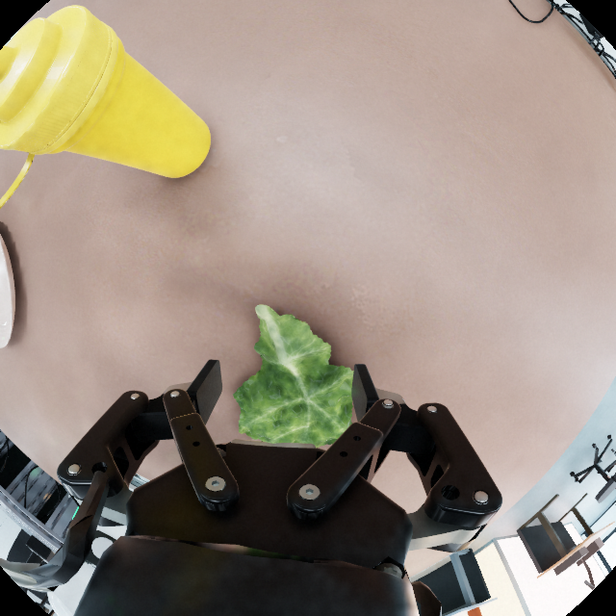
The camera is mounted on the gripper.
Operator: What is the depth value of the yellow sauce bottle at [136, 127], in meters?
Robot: 0.099 m
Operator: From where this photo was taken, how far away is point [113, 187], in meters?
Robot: 0.198 m
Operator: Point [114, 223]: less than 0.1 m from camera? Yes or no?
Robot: no
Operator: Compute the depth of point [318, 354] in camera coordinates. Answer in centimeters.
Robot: 23.2 cm
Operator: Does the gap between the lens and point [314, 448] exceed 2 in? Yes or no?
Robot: yes
